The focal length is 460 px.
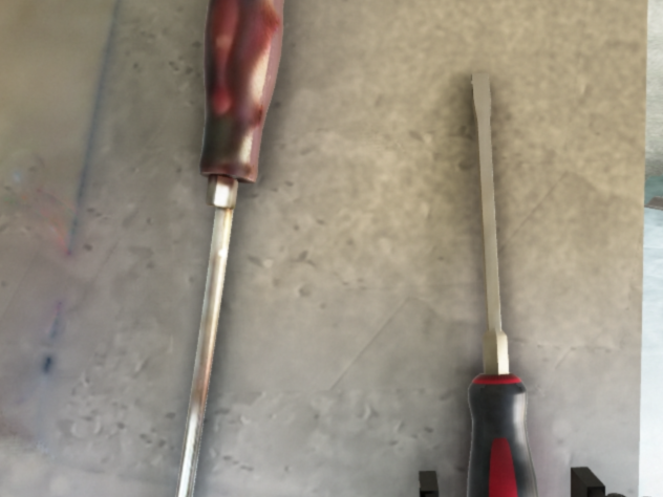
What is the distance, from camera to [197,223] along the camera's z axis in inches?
9.08

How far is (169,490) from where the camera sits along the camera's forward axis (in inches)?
8.47

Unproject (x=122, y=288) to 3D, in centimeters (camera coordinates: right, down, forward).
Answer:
(-9.4, 2.0, 23.2)

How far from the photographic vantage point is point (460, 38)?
0.22 m

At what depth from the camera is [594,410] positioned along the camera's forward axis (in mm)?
188

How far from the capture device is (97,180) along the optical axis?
24.1 cm

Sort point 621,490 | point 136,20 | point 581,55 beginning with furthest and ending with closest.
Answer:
point 136,20 > point 581,55 > point 621,490

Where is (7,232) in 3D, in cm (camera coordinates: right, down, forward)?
(-14.6, -0.6, 24.4)

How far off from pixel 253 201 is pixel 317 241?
35 mm

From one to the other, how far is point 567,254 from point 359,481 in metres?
0.14

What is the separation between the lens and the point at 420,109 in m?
0.22

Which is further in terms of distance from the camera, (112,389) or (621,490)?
(112,389)

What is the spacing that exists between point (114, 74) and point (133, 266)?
9.1 cm

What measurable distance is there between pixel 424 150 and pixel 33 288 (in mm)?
193

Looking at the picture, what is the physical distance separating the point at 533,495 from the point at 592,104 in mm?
179

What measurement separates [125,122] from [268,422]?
156 mm

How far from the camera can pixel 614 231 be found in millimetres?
199

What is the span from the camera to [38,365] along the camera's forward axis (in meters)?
0.23

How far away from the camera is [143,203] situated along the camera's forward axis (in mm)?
236

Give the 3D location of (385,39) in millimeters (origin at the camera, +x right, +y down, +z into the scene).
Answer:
(28, -99, 229)

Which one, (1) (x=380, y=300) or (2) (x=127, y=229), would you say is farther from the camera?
(2) (x=127, y=229)

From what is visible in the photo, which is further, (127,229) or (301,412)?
(127,229)

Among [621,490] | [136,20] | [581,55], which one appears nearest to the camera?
[621,490]
